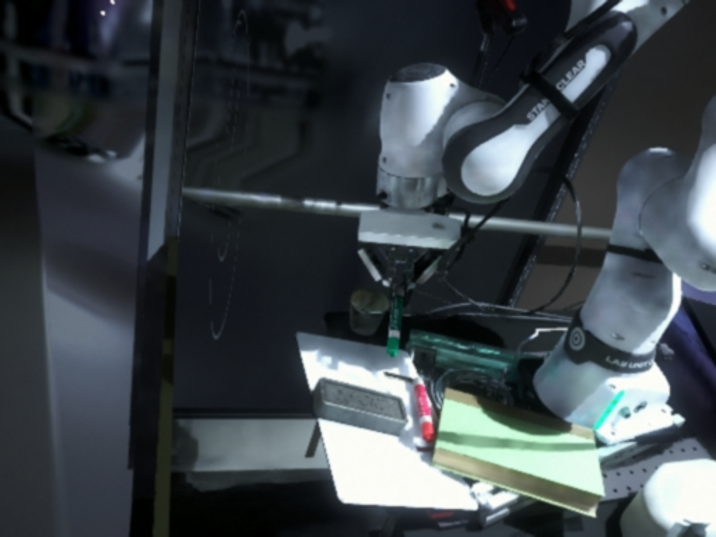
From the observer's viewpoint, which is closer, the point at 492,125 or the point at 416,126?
the point at 492,125

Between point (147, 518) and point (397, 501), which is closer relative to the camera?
point (397, 501)

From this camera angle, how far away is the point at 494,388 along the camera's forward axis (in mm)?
1020

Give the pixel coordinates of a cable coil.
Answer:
(456, 374)

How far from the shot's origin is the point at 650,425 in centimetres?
95.5

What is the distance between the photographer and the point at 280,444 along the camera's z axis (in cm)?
211.0

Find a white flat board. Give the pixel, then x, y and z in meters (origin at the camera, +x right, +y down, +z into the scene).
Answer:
(358,470), at (0.001, 0.247, 0.767)

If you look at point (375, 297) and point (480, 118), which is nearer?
point (480, 118)

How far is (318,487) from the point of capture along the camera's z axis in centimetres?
200.4

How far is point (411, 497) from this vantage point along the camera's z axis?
0.768 metres

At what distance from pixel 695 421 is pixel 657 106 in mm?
1054

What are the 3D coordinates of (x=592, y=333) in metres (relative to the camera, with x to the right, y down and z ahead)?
(0.329, 0.091, 0.883)

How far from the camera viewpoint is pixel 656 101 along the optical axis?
5.781 ft

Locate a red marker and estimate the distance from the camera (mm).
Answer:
(424, 403), 906 mm

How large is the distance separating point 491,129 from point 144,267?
3.461ft

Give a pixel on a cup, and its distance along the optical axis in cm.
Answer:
(362, 325), 106.8 cm

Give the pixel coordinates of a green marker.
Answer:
(397, 291)

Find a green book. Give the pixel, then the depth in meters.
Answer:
[560, 477], 0.797 meters

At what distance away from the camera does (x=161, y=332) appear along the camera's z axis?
1.503 m

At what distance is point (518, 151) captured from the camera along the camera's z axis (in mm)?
714

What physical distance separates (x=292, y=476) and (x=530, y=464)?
134.7 cm

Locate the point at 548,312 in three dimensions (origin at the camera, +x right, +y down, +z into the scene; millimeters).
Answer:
(390, 90, 1284)

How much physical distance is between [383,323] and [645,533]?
519mm
